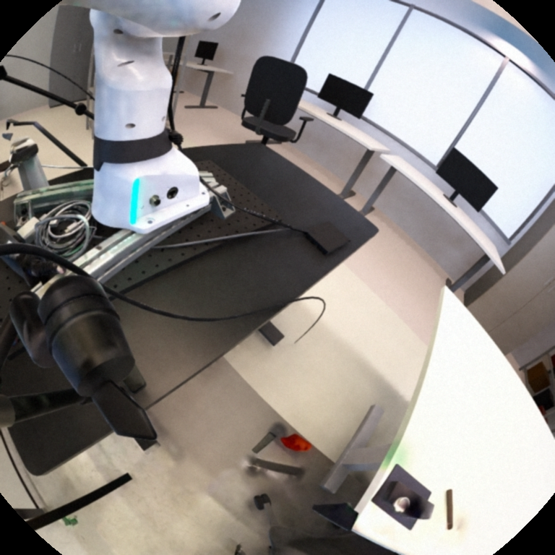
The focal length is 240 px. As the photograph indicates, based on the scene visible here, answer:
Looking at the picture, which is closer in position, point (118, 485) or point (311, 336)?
point (118, 485)

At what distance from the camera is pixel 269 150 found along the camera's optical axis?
0.875m

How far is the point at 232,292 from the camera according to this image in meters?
0.391

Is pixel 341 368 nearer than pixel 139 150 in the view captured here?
No

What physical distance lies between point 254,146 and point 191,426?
1132mm

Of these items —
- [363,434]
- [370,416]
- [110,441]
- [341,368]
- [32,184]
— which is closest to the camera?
[32,184]

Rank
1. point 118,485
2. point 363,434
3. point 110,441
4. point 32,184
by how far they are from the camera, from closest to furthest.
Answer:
point 32,184
point 118,485
point 110,441
point 363,434

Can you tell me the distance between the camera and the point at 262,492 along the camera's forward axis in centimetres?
69.3

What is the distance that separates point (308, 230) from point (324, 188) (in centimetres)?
32.7

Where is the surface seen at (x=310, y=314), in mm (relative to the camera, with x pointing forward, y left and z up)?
(1359, -187, -212)

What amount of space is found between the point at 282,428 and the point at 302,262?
2.604 ft

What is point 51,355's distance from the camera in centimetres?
6.1

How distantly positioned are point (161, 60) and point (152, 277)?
335 mm

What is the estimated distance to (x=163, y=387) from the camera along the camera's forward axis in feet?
0.847

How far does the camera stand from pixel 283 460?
810mm

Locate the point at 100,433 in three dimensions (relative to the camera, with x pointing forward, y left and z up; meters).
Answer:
(0.188, 0.207, -0.182)

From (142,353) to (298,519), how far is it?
3.307 feet

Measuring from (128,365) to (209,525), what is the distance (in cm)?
102.3

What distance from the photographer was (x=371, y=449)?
75.1cm

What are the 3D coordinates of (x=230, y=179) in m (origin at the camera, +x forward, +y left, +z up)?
(0.597, 0.123, 0.259)

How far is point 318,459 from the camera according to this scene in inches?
33.45

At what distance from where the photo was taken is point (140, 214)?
32.6 centimetres

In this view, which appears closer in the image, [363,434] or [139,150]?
[139,150]
